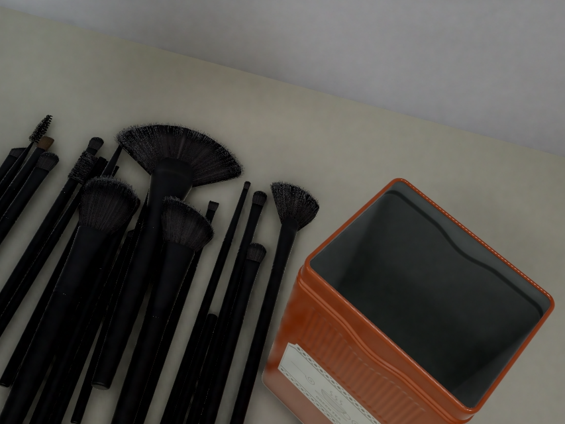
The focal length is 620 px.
Prompt: camera to the thin black makeup brush at <176, 385> longer than camera to the large black fan brush at <162, 158>? (Y/N)
Response: N

Prompt: Roughly how far is the small black fan brush at <293, 212> from the thin black makeup brush at <176, 385> in the actual scene (cm)? Round it.
Response: about 13 centimetres

Prompt: Find the distance between the small black fan brush at <293, 212> and the camera. In cm, please. Round it.
Response: about 40 centimetres

Prompt: How far is the black angled blush brush at <188, 228> from me, looking through this camera (cm)? Round it.
Response: about 37 centimetres

Prompt: Which one is more distant from the lens: the black powder brush at <95, 210> or pixel <34, 367>?
Response: the black powder brush at <95, 210>

Prompt: ok so pixel <30, 143> and pixel <231, 336>, which one is further away from the camera in this shot
Response: pixel <30, 143>

Prompt: Estimate how far from the lens pixel <418, 209> is. In cm, please. Round it.
Response: about 27 centimetres

